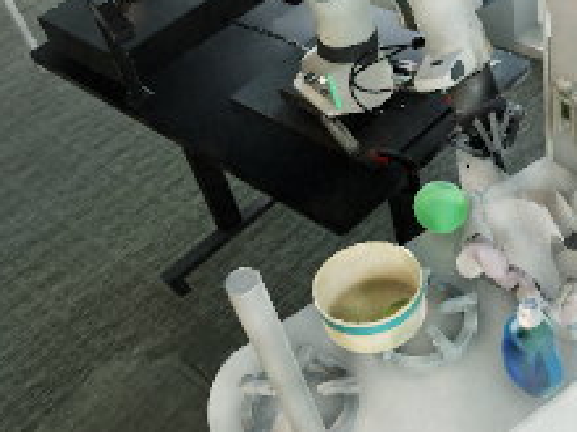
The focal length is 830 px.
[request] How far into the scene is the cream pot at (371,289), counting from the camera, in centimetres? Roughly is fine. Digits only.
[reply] 97
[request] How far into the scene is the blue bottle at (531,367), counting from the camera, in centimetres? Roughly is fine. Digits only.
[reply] 80
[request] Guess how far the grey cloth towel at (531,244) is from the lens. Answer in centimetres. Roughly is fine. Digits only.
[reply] 95
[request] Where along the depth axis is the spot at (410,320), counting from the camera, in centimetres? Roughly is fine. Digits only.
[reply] 88
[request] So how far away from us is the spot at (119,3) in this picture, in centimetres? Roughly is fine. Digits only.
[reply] 128
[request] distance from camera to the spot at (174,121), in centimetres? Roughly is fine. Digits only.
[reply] 192
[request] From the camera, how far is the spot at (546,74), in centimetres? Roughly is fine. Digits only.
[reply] 103
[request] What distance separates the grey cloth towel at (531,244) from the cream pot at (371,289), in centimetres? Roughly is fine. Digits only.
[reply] 20
